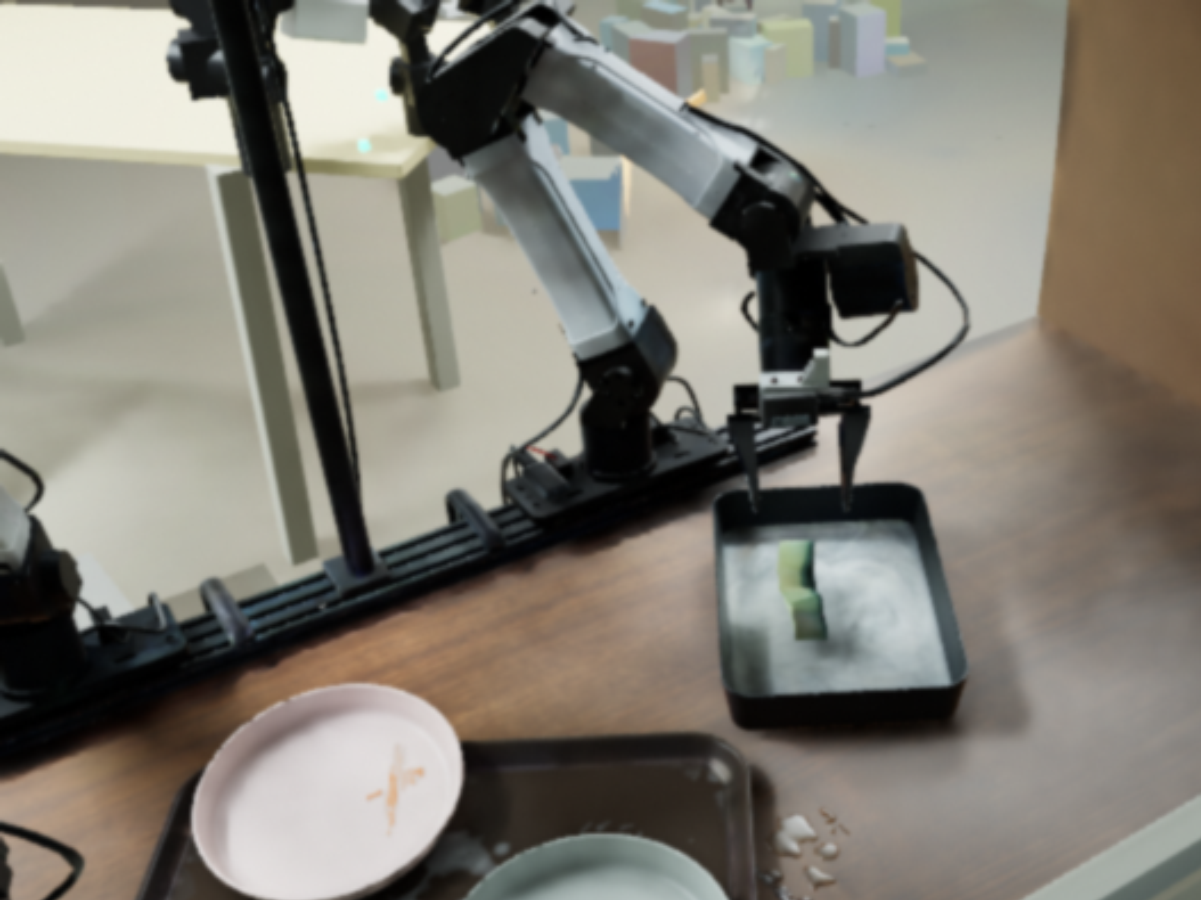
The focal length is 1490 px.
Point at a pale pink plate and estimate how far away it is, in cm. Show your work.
Position in the image: (361, 796)
Opposite edges: (202, 859), (454, 733)
Size in the image = √((454 - 202)² + (859 - 733)²) = 282 px
True size ≈ 18.5 cm
Distance from the camera = focal length · true size / size in the image = 1490 · 18.5 / 282 = 97.7 cm
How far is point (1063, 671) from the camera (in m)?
1.16
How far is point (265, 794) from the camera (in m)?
1.05
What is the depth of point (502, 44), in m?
1.10
